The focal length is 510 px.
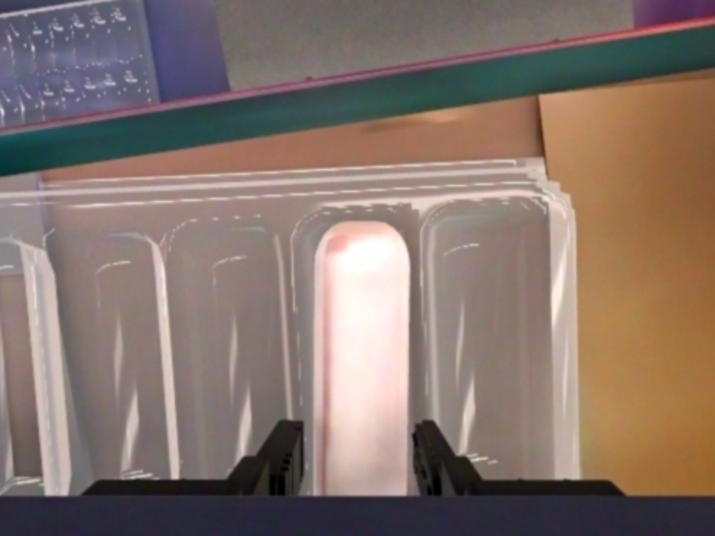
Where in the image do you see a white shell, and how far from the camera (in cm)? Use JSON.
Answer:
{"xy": [348, 335], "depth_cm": 15.6}

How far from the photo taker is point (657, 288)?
19.2 centimetres

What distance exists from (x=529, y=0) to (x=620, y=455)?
658 mm

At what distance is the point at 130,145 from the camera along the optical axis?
199 millimetres

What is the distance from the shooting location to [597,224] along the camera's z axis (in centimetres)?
19.1

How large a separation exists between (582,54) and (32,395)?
0.246 meters

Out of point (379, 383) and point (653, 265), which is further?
point (653, 265)

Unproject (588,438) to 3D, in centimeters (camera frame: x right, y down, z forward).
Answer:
(8.9, 6.5, 19.4)

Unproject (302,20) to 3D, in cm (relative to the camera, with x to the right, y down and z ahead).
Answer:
(-7.2, -32.6, 68.3)

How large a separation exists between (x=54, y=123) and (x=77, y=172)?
0.022m

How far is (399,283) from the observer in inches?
6.23

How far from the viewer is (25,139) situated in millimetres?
200

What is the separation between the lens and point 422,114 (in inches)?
7.62

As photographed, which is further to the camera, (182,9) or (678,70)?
(182,9)

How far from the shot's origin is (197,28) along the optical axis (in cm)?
99.8

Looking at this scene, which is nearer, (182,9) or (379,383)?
(379,383)

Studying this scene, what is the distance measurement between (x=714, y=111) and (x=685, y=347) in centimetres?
8.8

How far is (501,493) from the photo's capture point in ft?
0.270
